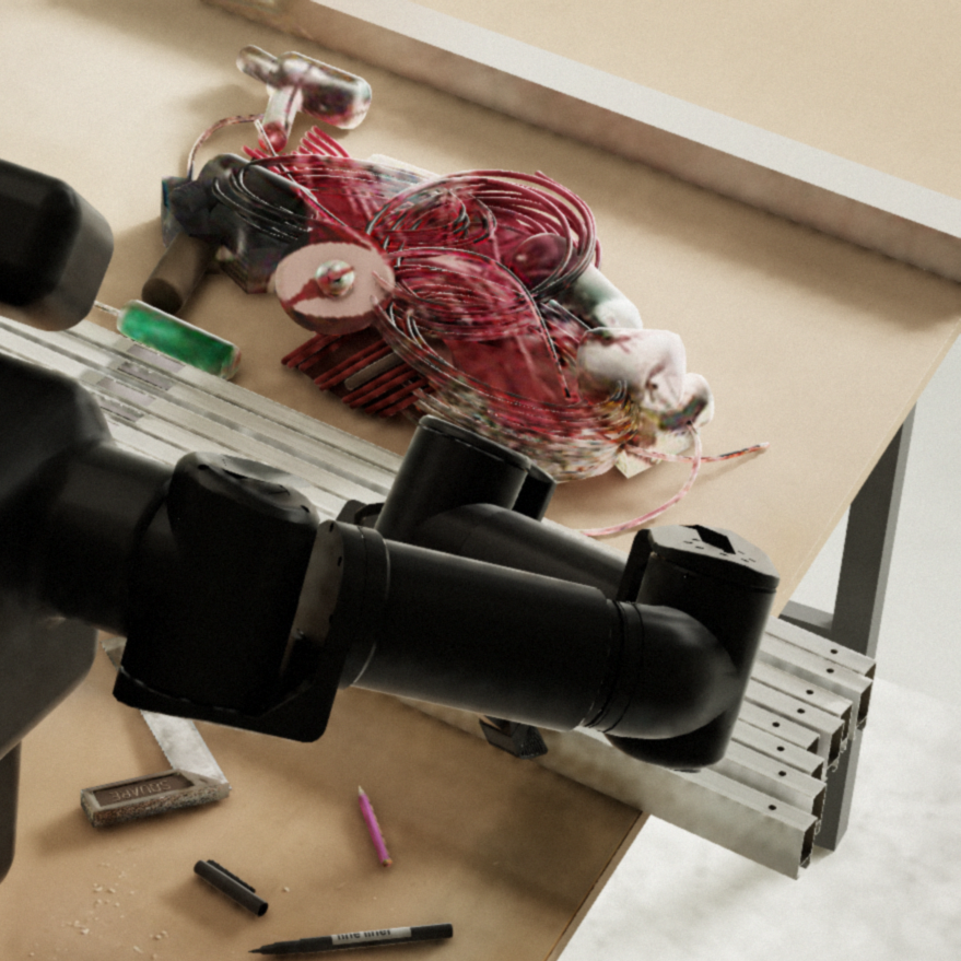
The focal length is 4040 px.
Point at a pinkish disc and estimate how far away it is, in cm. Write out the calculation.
Location: (323, 279)
Opposite edges: (308, 230), (371, 414)
Apparent span = √((371 - 308)² + (414 - 230)²) = 194 px
Real span ≈ 15.8 cm
Distance = focal length · real span / apparent span = 4040 · 15.8 / 194 = 329.0 cm
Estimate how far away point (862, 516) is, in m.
4.026
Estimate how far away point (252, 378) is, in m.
3.271
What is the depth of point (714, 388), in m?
3.282
